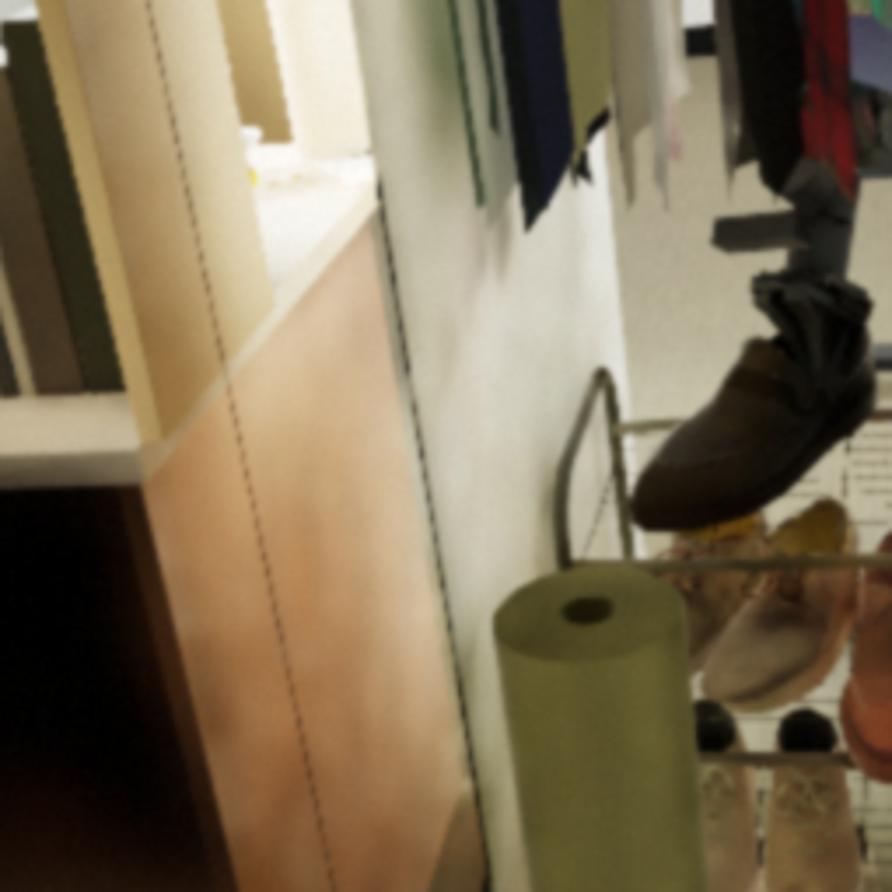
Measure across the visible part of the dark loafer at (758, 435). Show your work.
Actual size ≈ 11.0 cm
Opposite edges: (717, 386), (797, 480)
Apparent size = sqrt((797 - 717)^2 + (480 - 386)^2) = 123 px
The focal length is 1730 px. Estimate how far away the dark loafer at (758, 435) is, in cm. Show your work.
Depth = focal length * actual size / apparent size = 1730 * 11.0 / 123 = 154.7 cm
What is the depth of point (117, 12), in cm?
116.4
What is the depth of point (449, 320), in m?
1.221
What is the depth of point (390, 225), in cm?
109.3
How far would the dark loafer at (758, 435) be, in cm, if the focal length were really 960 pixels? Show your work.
Depth = focal length * actual size / apparent size = 960 * 11.0 / 123 = 85.9 cm
